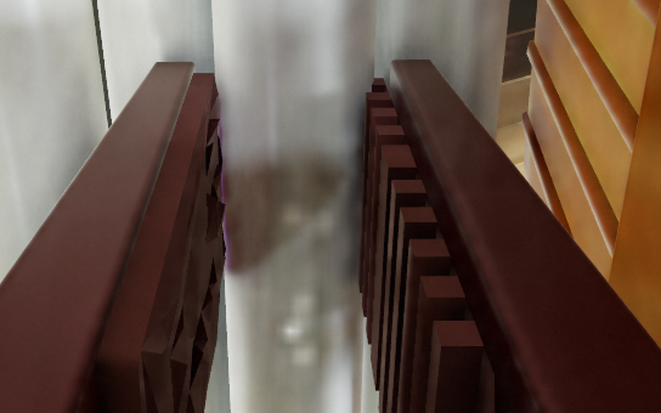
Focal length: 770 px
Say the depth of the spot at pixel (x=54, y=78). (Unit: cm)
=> 6.8 centimeters
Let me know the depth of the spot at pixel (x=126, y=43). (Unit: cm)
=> 7.3 centimeters
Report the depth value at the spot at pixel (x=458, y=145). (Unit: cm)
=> 5.6 centimeters
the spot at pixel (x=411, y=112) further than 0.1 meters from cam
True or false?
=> false
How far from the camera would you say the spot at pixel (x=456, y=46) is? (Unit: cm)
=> 7.5 centimeters
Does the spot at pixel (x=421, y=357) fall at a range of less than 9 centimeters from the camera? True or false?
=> true
